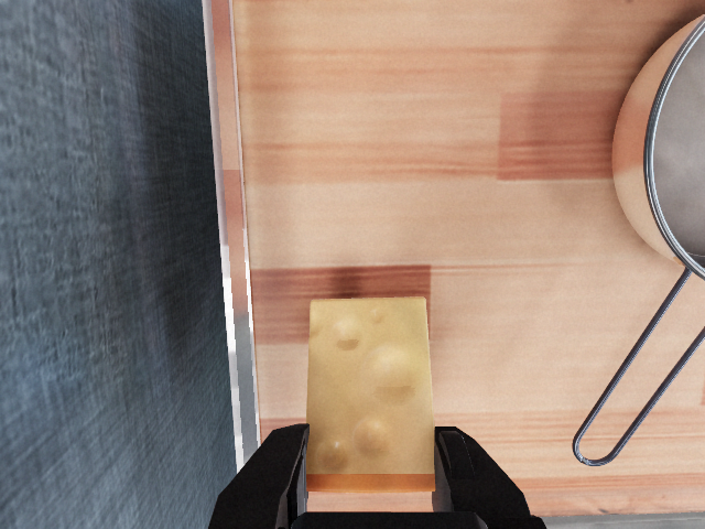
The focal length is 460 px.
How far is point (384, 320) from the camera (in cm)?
14.6
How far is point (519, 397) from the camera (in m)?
0.182
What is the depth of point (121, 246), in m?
0.203
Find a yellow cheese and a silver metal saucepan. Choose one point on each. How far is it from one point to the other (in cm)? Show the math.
Yellow cheese: at (360, 357), depth ≈ 14.1 cm
Silver metal saucepan: at (672, 107), depth ≈ 15.9 cm
Difference across the image ≈ 13.7 cm
Depth difference = 15.9 - 14.1 = 1.8 cm
Distance = √(difference across the image² + depth difference²) = √(13.7² + 1.8²) = 13.8 cm
